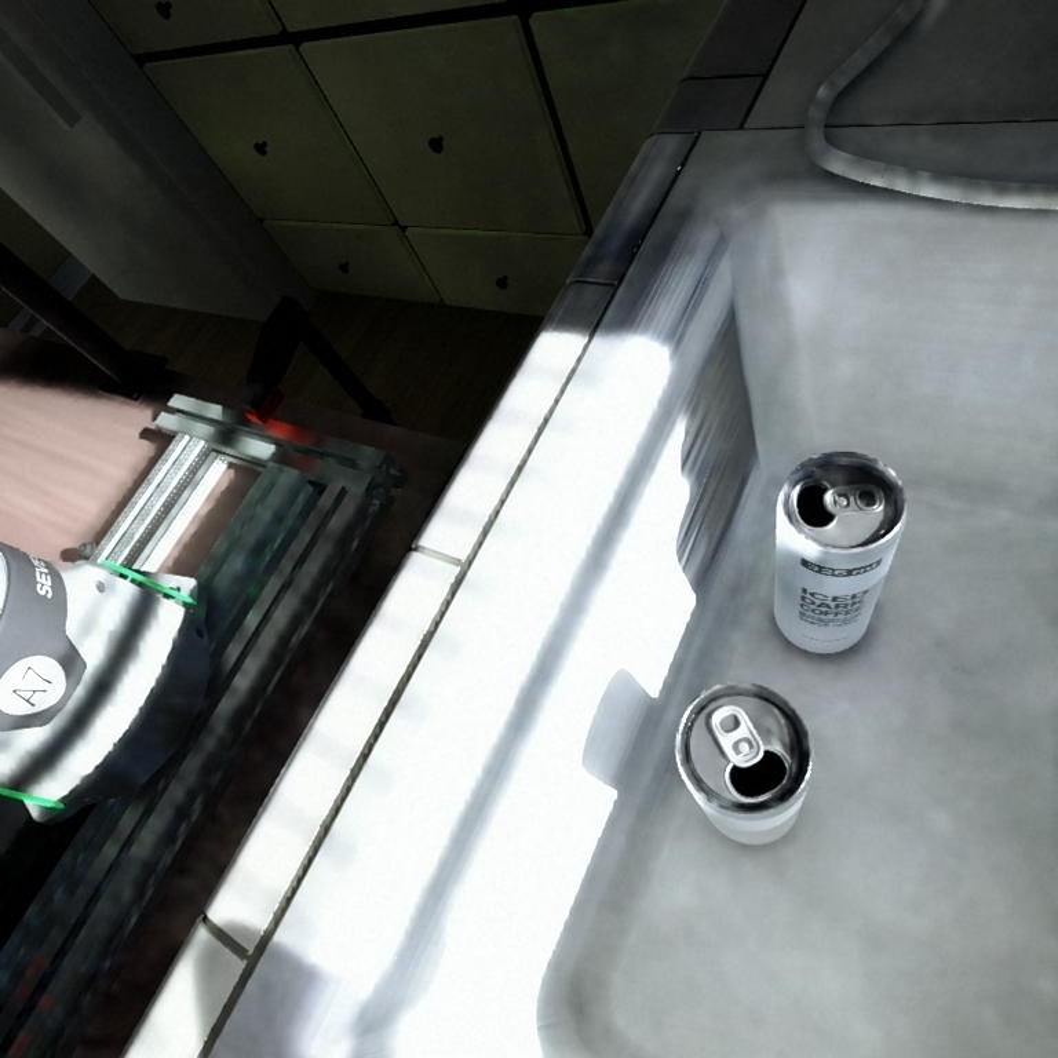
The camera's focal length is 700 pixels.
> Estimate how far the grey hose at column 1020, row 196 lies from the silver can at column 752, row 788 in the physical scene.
0.257 m
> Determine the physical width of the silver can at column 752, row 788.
0.055 m
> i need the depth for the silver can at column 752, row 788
0.298 m
